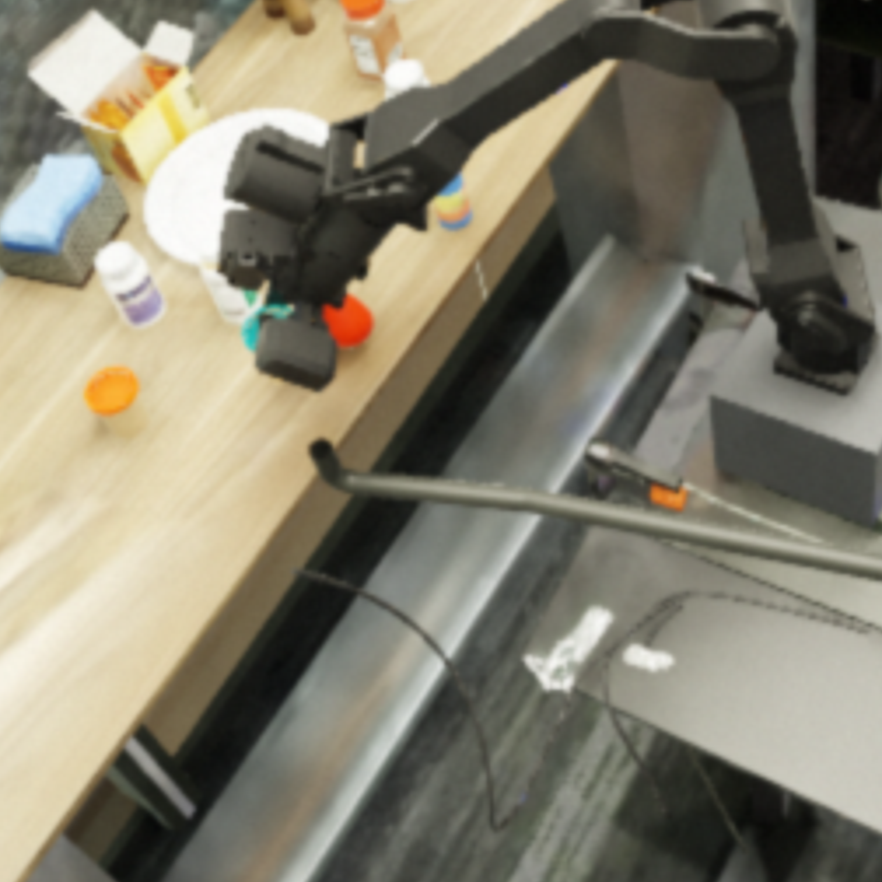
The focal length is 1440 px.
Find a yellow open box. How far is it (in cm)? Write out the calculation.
Location: (64, 71)
Edge pixels: (80, 21), (181, 140)
Size in the image = √((181 - 80)² + (140 - 21)²) = 156 px
Physical size ≈ 17.0 cm
Distance = focal length × physical size / size in the image = 1440 × 17.0 / 156 = 156.9 cm
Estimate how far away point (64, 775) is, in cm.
114.2
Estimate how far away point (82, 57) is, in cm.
154.7
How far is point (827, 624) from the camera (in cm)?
120.8
